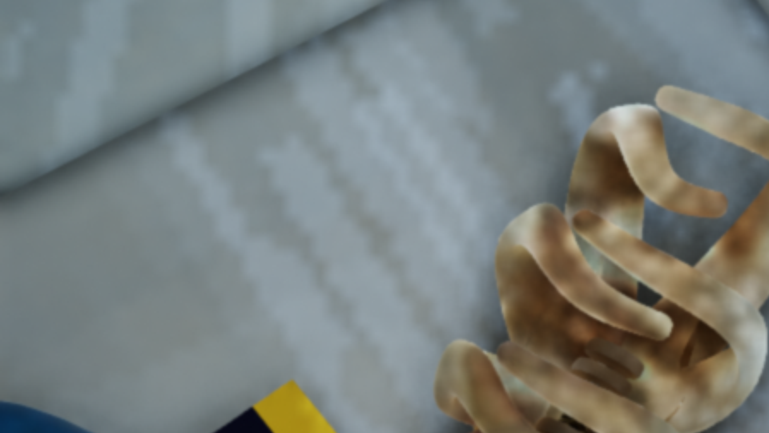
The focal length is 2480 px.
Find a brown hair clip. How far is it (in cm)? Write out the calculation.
Location: (574, 428)
Endpoints: (505, 319), (717, 422)
Size in the image = √((717 - 505)² + (422 - 319)²) = 236 px
Actual size ≈ 3.3 cm
Distance from the camera = focal length × actual size / size in the image = 2480 × 3.3 / 236 = 34.7 cm
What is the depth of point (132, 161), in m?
0.368
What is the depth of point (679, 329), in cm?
34.7
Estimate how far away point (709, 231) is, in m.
0.363
